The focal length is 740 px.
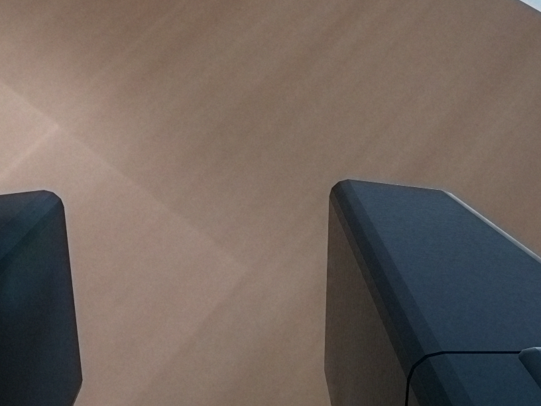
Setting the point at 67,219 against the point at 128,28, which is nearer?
the point at 67,219

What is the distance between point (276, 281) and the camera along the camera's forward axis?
0.544 ft

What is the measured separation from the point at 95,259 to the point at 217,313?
3.1 centimetres

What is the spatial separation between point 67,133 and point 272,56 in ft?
0.183

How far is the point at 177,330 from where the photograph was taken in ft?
0.527

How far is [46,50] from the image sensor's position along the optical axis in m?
0.195

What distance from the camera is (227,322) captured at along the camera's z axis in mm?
161

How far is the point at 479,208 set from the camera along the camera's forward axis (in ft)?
0.574

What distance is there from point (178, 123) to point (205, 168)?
0.049ft

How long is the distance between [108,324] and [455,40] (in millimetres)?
115

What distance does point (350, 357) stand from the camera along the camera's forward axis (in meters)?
0.062

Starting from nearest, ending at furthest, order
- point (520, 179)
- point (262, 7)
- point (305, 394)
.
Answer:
point (305, 394) → point (520, 179) → point (262, 7)

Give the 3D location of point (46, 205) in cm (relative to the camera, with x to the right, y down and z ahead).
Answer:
(-2.1, 0.0, 7.1)

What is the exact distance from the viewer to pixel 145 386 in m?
0.155

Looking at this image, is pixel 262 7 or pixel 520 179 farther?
pixel 262 7

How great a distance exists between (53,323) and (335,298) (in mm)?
27

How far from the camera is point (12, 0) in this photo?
7.97 inches

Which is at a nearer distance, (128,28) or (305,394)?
(305,394)

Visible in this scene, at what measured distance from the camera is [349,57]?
0.195 meters

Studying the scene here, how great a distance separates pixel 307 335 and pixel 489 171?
2.39 inches

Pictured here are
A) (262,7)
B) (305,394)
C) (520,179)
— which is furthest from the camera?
(262,7)

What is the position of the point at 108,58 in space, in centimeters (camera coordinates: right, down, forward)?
(-4.2, -3.7, 19.4)

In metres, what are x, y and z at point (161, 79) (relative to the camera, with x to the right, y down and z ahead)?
(-0.028, -0.031, 0.191)
